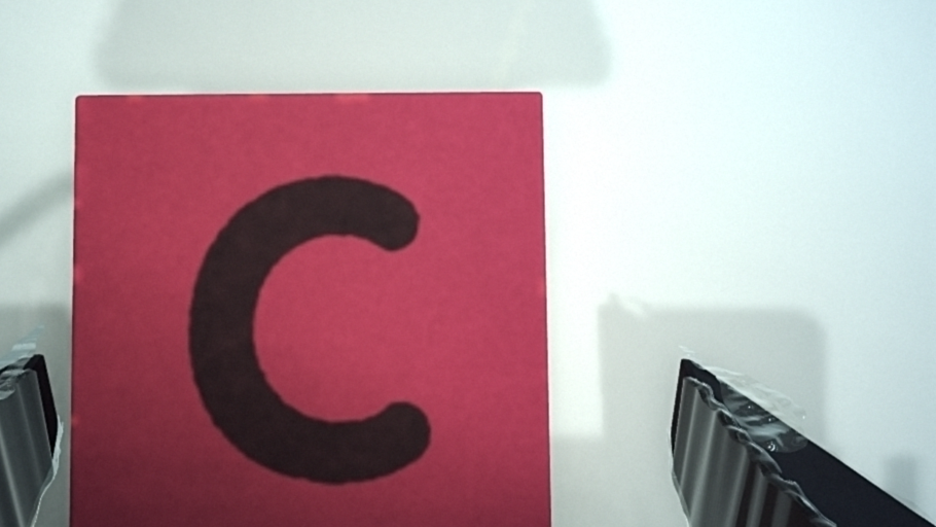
Does the direction the gripper faces take it within 4 centimeters of pixel x=933, y=415? (yes/no)
no

How far forward, along the gripper's axis, is pixel x=857, y=115 from the tips of the jaws?
Roughly 5 centimeters ahead of the tips.

Please say whether pixel x=569, y=70 lies to the right of the robot's hand. (yes/no)
yes

Tell me whether the hand should shift up or down, as the wrist camera sees it, to point at pixel x=569, y=70.
Up in the wrist-cam view.

Aligning with pixel x=857, y=115. Lateral correction? Vertical correction?
Shift it 8 centimeters right and 2 centimeters up.

Let me know the depth of pixel x=933, y=415.
It's 14 centimeters away.

Please estimate how far pixel x=569, y=70 lies ahead of the gripper tips along its pointing axis.
Roughly 5 centimeters.

